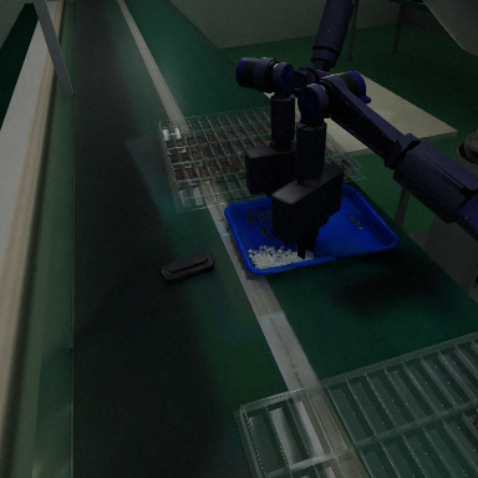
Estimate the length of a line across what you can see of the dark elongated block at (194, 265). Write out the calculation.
Real size ≈ 10.1 cm
Endpoints: (164, 276), (211, 259)
Size in the image = √((211 − 164)² + (276 − 259)²) = 50 px
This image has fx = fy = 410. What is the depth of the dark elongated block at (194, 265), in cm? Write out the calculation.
Depth = focal length × real size ÷ size in the image = 410 × 10.1 ÷ 50 = 82.8 cm
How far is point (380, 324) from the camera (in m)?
0.72
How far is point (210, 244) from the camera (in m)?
0.91
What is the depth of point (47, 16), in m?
1.46
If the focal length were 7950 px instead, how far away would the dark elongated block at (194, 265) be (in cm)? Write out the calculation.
Depth = focal length × real size ÷ size in the image = 7950 × 10.1 ÷ 50 = 1605.9 cm
